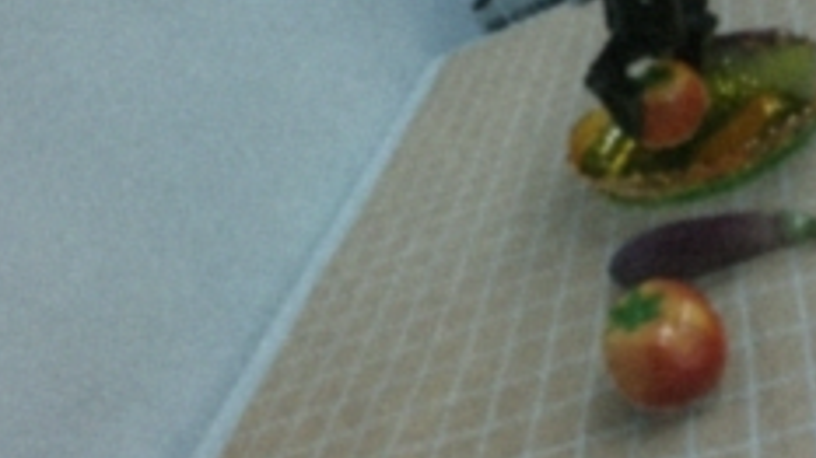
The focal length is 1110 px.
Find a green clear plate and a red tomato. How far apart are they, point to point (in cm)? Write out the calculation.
Green clear plate: at (642, 204), depth ≈ 91.4 cm
Red tomato: at (670, 337), depth ≈ 66.6 cm
Difference in the image plane ≈ 5.8 cm
Depth difference = 91.4 − 66.6 = 24.8 cm
Total distance = √(difference in the image plane² + depth difference²) = √(5.8² + 24.8²) = 25.5 cm
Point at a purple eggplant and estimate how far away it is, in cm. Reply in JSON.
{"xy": [660, 249], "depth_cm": 80.9}
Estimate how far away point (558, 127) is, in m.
1.243
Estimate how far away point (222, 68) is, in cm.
122.3
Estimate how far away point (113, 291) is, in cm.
94.0
